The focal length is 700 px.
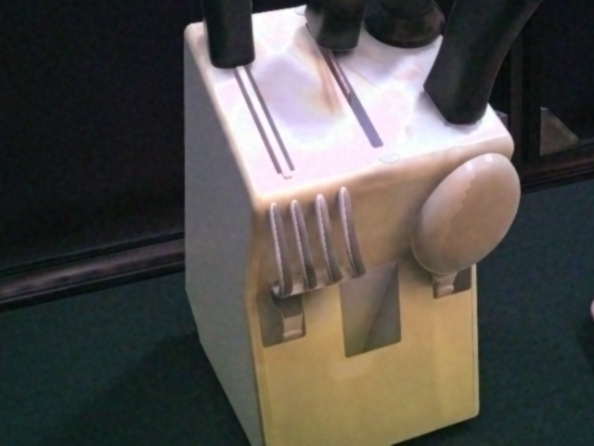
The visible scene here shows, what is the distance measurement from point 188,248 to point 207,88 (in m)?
0.10

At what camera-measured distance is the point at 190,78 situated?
0.638ft

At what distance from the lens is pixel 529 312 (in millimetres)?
297

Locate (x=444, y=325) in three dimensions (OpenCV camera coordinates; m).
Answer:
(0.044, 0.031, 0.214)

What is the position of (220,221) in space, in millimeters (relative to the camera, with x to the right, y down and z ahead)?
(-22, 0, 198)

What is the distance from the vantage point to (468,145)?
17.3 centimetres

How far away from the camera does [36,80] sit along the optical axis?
0.34 m

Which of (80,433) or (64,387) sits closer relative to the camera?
(80,433)

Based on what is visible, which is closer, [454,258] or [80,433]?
[454,258]

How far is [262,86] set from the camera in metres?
0.18

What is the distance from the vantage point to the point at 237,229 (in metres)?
0.18

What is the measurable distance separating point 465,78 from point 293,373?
0.09 meters

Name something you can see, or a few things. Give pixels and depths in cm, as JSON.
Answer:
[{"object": "fork", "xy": [290, 290], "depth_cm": 16.3}, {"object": "paring knife", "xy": [487, 21], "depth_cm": 15.0}, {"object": "spoon", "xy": [463, 239], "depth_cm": 17.3}]

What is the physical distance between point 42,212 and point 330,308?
0.22 meters

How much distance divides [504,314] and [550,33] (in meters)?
0.20

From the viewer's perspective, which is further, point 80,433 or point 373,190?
point 80,433

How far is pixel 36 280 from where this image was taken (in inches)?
13.69

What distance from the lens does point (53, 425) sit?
260 millimetres
